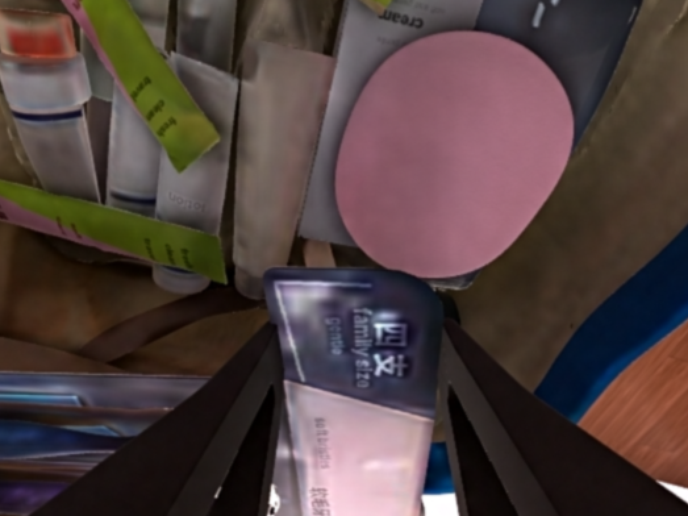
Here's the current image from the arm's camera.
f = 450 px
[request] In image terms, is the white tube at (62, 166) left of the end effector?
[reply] Yes.
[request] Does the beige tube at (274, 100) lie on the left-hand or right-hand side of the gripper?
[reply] Left.
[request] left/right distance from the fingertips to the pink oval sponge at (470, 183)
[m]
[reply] 0.044 meters right.
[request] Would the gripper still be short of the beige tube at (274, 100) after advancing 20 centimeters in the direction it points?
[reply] No.
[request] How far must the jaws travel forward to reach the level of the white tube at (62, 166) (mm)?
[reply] Approx. 89 millimeters.
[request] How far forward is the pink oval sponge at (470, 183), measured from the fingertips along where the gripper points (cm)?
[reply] Approx. 8.2 centimeters.
